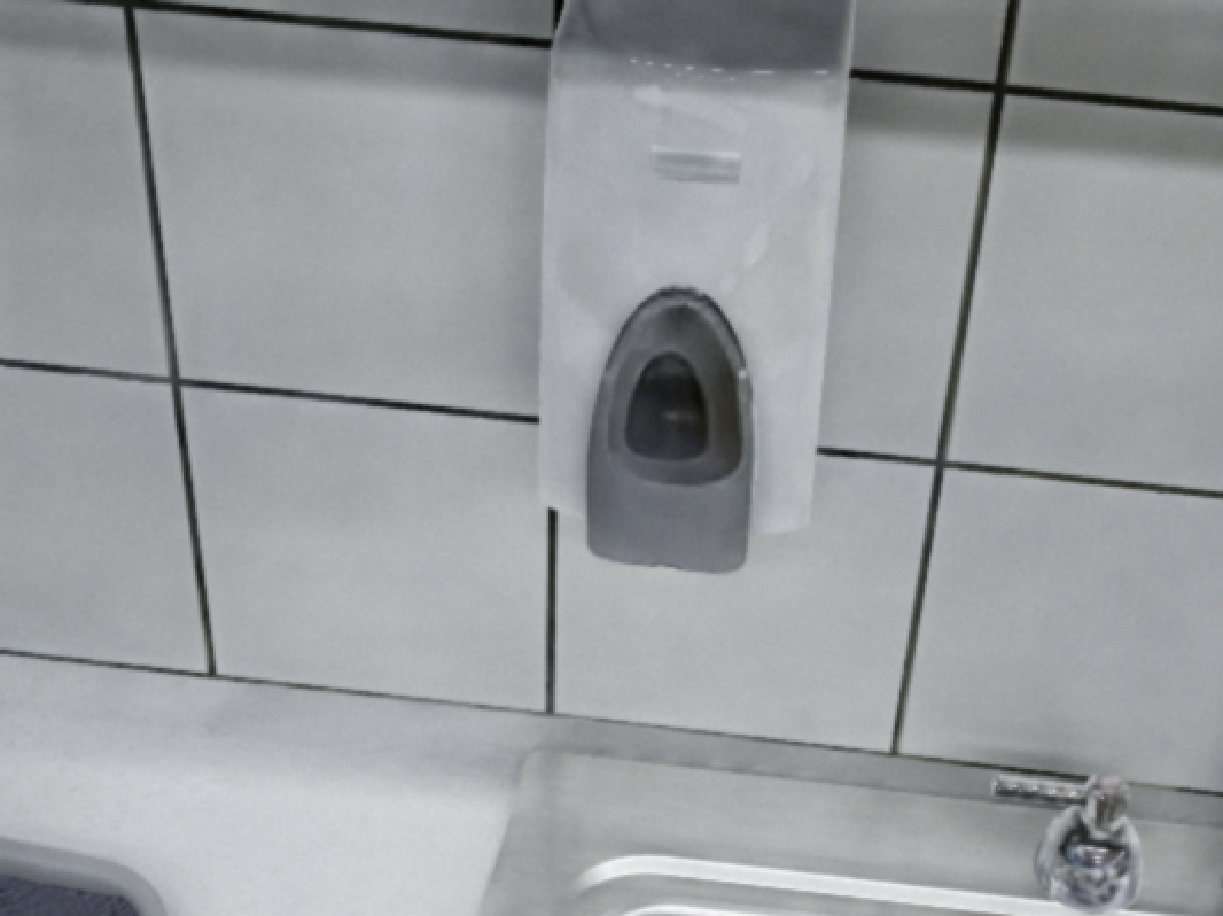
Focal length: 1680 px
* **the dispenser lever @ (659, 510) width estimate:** 0.075 metres
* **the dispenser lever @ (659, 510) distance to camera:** 0.765 metres
